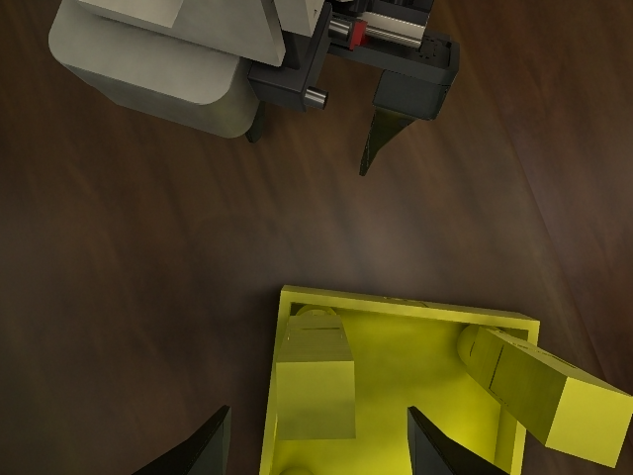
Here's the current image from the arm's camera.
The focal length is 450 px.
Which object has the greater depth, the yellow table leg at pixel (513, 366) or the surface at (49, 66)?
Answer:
the surface at (49, 66)
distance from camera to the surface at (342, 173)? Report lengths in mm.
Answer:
approximately 311 mm
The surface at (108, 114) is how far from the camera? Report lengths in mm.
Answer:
approximately 311 mm
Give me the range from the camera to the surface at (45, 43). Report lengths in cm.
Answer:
approximately 31.0 cm
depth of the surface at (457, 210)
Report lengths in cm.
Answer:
approximately 31.1 cm
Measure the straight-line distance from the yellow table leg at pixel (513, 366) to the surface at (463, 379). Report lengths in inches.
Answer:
approximately 3.4 in
